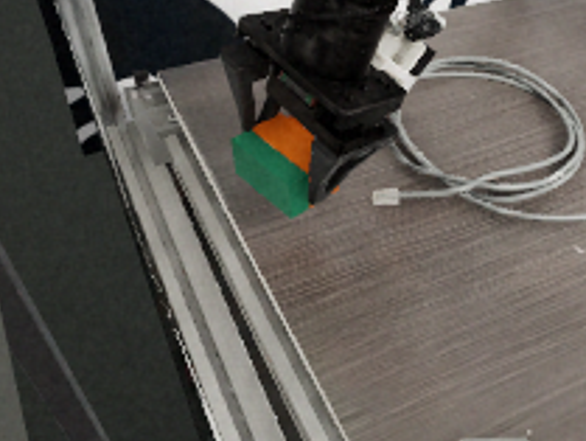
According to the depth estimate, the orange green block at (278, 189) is 0.50 m from the camera.
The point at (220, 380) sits 0.54 m from the camera.
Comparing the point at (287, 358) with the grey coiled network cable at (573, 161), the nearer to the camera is the point at (287, 358).
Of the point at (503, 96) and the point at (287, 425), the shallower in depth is the point at (287, 425).
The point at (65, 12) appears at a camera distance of 0.67 m.
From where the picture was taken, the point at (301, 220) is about 0.58 m away.
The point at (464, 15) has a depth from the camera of 0.79 m.
